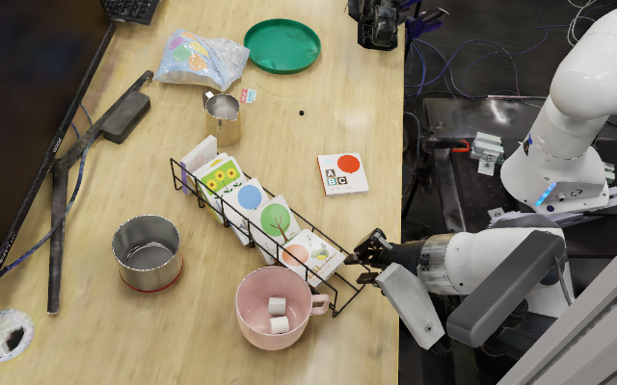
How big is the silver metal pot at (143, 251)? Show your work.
Actual span ≈ 13.6 cm
Opposite edges: (139, 215), (158, 291)
Span in pixels = √((158 − 139)² + (291 − 215)²) = 78 px
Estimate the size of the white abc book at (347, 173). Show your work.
Actual span ≈ 9.1 cm
Opposite edges: (321, 176), (364, 172)
Span in pixels = √((364 − 321)² + (176 − 172)²) = 43 px
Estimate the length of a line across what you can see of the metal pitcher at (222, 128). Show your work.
Actual span ≈ 10.9 cm
Opposite edges: (220, 94), (224, 147)
Span in pixels = √((224 − 220)² + (147 − 94)²) = 53 px
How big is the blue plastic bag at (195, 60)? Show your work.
Actual span ≈ 18.1 cm
Opposite edges: (162, 53), (241, 72)
Span in pixels = √((241 − 162)² + (72 − 53)²) = 81 px
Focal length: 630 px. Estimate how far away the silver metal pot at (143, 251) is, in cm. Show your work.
Distance from the camera = focal length × actual span ÷ span in pixels = 630 × 13.6 ÷ 78 = 109.8 cm
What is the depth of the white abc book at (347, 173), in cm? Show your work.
Distance from the camera = focal length × actual span ÷ span in pixels = 630 × 9.1 ÷ 43 = 133.3 cm
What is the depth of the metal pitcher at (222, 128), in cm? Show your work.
Distance from the camera = focal length × actual span ÷ span in pixels = 630 × 10.9 ÷ 53 = 129.6 cm
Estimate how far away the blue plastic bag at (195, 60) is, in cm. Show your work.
Distance from the camera = focal length × actual span ÷ span in pixels = 630 × 18.1 ÷ 81 = 140.8 cm
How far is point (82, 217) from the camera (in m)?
1.192
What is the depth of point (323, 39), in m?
1.554
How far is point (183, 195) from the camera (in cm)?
124.1
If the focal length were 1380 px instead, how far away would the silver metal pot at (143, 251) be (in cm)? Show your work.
Distance from the camera = focal length × actual span ÷ span in pixels = 1380 × 13.6 ÷ 78 = 240.6 cm
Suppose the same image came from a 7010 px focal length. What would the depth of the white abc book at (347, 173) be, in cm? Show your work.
Distance from the camera = focal length × actual span ÷ span in pixels = 7010 × 9.1 ÷ 43 = 1483.5 cm
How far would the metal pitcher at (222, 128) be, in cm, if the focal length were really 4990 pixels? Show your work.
Distance from the camera = focal length × actual span ÷ span in pixels = 4990 × 10.9 ÷ 53 = 1026.2 cm
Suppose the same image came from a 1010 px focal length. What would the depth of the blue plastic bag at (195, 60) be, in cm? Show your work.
Distance from the camera = focal length × actual span ÷ span in pixels = 1010 × 18.1 ÷ 81 = 225.7 cm
